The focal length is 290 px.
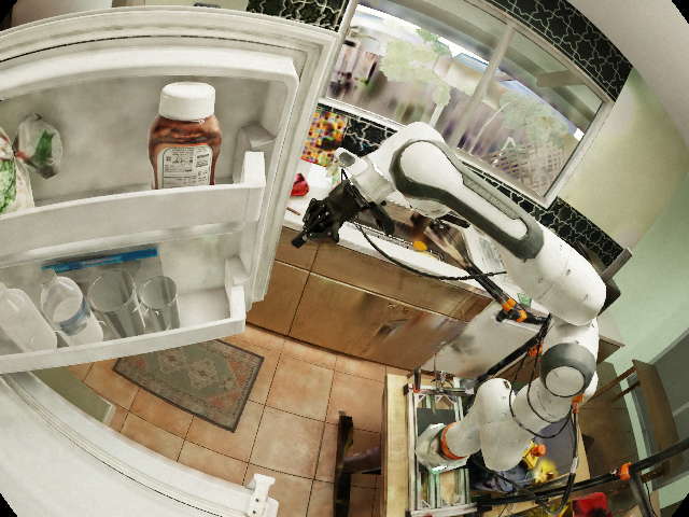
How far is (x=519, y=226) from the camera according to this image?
340 mm

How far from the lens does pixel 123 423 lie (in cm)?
100.8

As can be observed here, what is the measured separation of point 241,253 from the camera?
474 mm

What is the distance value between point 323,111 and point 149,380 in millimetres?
1775

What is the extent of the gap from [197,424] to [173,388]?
243 millimetres

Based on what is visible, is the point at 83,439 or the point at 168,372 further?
the point at 168,372

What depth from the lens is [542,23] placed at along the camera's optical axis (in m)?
0.869

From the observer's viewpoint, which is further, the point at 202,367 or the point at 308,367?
the point at 308,367

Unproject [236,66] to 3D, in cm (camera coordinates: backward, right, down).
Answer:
(-21.7, -10.3, -18.2)

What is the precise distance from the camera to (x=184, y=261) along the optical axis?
0.438m

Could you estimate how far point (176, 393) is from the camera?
125.4 centimetres

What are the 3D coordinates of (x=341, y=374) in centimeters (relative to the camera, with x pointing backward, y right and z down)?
(-170.4, -1.7, 72.7)

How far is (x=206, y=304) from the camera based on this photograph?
1.619ft

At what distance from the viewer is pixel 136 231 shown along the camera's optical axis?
0.226 meters

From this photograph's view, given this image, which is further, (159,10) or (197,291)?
(197,291)

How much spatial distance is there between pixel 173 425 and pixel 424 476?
4.029ft

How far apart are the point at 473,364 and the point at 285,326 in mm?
1242
